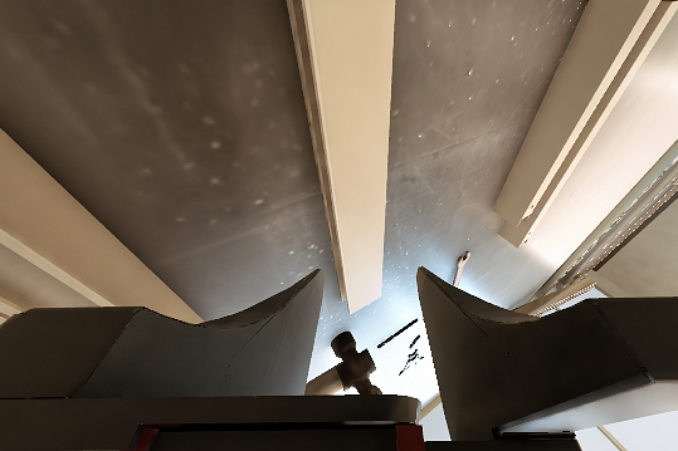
What's the left-right separation from the fingertips to the spot at (110, 58)?
=> Left: 8.2 centimetres.
Fingertips to the spot at (261, 234): how far?
=> About 7.0 centimetres.
Is the spot at (517, 45) leftwards compared to the claw? Write 1 for yes and 0 for no.
=> 0
I need the approach-axis distance from the fingertips to the spot at (517, 45).
=> About 12.6 centimetres.
how far forward along the gripper's pointing direction is the spot at (110, 58) relative to the finger tips
=> About 1.0 centimetres.
